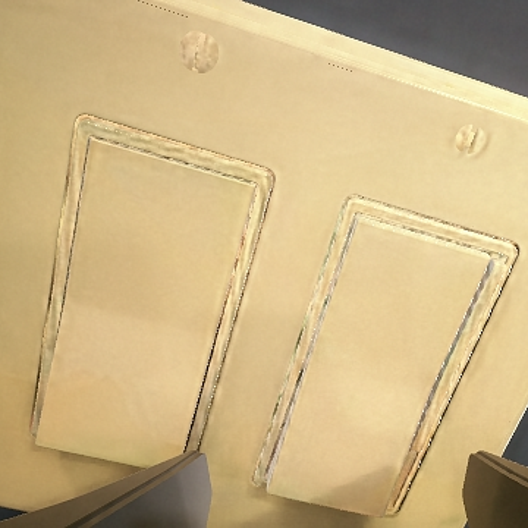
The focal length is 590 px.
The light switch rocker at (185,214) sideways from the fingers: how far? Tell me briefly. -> Probably 2.6 cm to the left.
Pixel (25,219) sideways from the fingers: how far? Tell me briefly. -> Probably 5.4 cm to the left.
